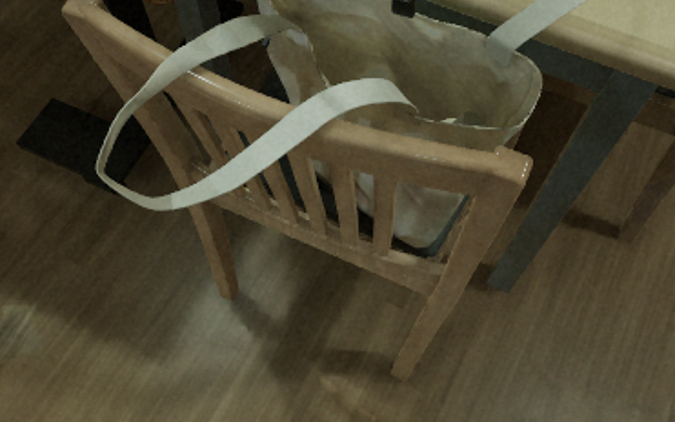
Determine the distance from the spot at pixel (100, 184) to the spot at pixel (128, 93).
[A] 0.72 metres
[B] 1.22 metres
Answer:
A
Given 3 metres, is the spot at pixel (157, 182) nearer the camera than that?
[A] Yes
[B] No
Answer:
A
What depth would a depth sensor at the camera report for the spot at pixel (108, 322)?
[A] 0.82 metres
[B] 1.37 metres
[C] 0.49 metres
Answer:
B
What's the depth to the spot at pixel (224, 128)?
[A] 1.15 metres
[B] 0.39 metres
[C] 0.67 metres
[D] 1.99 metres
Answer:
C
Determine the distance from the spot at pixel (146, 28) to the spot at pixel (210, 253).
[A] 0.55 metres
[B] 0.82 metres
[C] 1.22 metres
Answer:
A
Which one is less deep in the scene, the spot at pixel (210, 253) or the spot at pixel (146, 28)?
[A] the spot at pixel (210, 253)
[B] the spot at pixel (146, 28)
Answer:
A
How much distance separates the camera from the spot at pixel (100, 184)?
[A] 0.83 metres
[B] 2.41 metres
[C] 1.41 metres
Answer:
C
Depth of the spot at pixel (128, 93) from the viewer?
[A] 2.11 metres
[B] 0.75 metres
[C] 1.26 metres
Answer:
B
